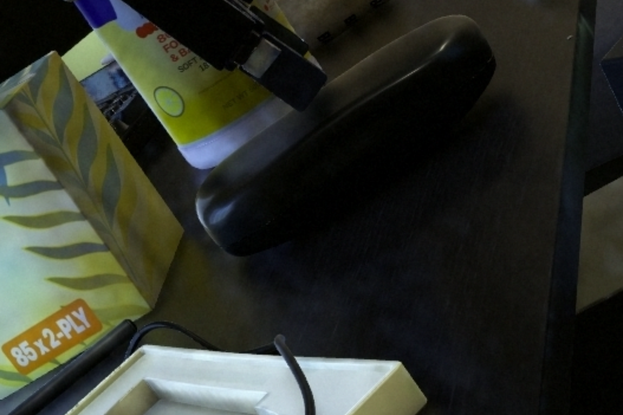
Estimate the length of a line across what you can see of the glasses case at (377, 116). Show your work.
Actual size ~ 16.5 cm
Endpoints: (210, 235), (486, 40)
Apparent size = sqrt((486 - 210)**2 + (235 - 40)**2) = 338 px
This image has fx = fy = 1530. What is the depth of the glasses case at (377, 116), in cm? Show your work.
Distance = focal length * actual size / apparent size = 1530 * 16.5 / 338 = 74.7 cm
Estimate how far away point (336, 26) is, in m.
1.098
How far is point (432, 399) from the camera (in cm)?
51.3
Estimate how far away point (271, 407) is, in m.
0.546
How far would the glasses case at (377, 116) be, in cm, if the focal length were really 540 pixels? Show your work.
Distance = focal length * actual size / apparent size = 540 * 16.5 / 338 = 26.4 cm
